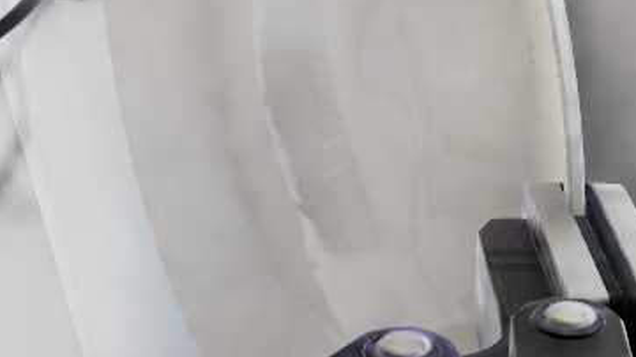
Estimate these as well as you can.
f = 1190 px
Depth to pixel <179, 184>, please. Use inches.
12.2 inches
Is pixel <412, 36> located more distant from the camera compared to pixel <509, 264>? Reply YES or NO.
YES
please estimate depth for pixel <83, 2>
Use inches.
19.7 inches
